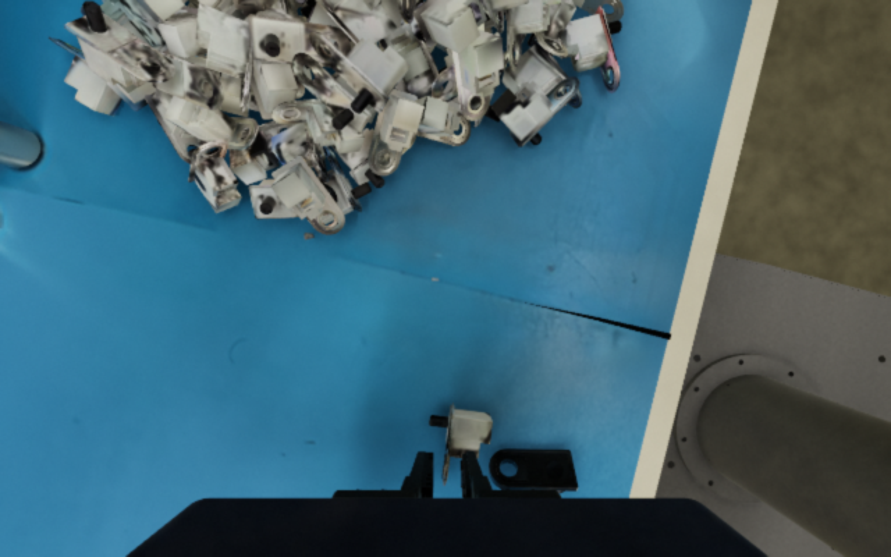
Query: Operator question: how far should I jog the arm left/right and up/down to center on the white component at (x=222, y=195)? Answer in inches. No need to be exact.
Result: 5 inches to the left, 5 inches up.
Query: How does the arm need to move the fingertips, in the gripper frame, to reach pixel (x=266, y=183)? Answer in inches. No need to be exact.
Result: 4 inches to the left, 5 inches up, 0 inches forward.
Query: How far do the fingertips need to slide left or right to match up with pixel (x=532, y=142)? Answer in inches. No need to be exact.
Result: 2 inches to the right.
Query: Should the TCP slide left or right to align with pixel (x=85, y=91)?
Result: Left.
